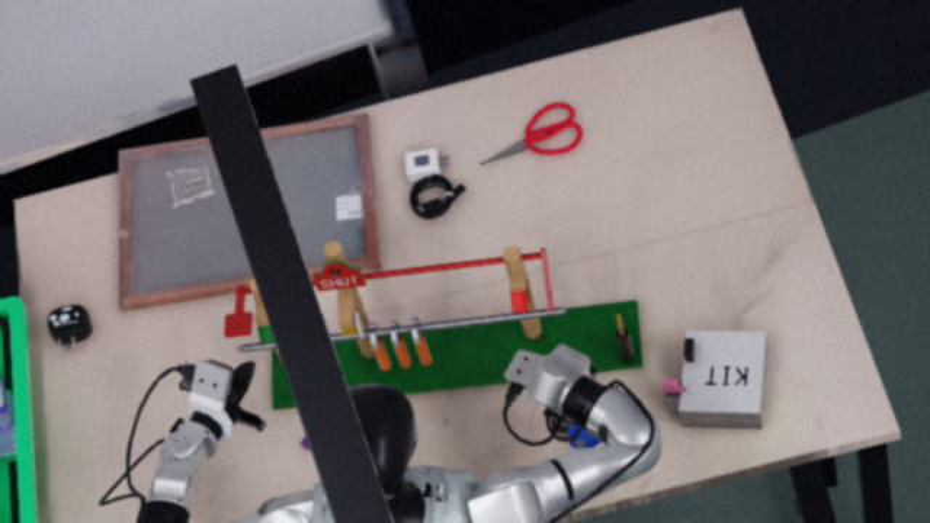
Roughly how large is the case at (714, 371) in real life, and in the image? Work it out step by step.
True span ≈ 13.5 cm
Edge pixels: (713, 428), (716, 331)
Span in pixels = √((716 - 713)² + (428 - 331)²) = 97 px
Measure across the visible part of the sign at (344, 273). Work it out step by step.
True span ≈ 6.9 cm
Edge pixels: (312, 277), (363, 271)
Span in pixels = √((363 - 312)² + (277 - 271)²) = 51 px
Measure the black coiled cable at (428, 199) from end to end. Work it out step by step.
True span ≈ 7.0 cm
Edge pixels: (416, 214), (447, 179)
Span in pixels = √((447 - 416)² + (214 - 179)²) = 47 px
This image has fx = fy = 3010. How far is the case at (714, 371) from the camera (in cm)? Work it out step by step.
Depth = focal length · true span / span in pixels = 3010 · 13.5 / 97 = 418.9 cm
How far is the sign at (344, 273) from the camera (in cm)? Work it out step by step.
Depth = focal length · true span / span in pixels = 3010 · 6.9 / 51 = 407.2 cm
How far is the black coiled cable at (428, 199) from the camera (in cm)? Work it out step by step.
Depth = focal length · true span / span in pixels = 3010 · 7.0 / 47 = 448.3 cm
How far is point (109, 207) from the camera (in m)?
4.489
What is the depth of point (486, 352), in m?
4.239
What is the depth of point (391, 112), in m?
4.499
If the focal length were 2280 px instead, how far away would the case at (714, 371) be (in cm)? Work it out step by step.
Depth = focal length · true span / span in pixels = 2280 · 13.5 / 97 = 317.3 cm
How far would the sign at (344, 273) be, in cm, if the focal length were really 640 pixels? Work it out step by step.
Depth = focal length · true span / span in pixels = 640 · 6.9 / 51 = 86.6 cm
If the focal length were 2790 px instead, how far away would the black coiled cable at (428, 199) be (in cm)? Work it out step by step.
Depth = focal length · true span / span in pixels = 2790 · 7.0 / 47 = 415.5 cm
